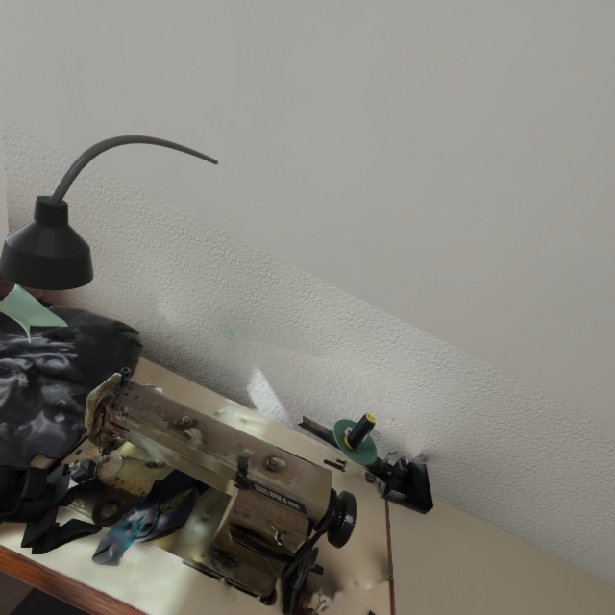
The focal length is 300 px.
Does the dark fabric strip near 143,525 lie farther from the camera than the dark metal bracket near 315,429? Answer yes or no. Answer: No.
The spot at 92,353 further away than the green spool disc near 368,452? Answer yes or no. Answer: No.
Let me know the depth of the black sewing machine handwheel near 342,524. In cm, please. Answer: 52.0
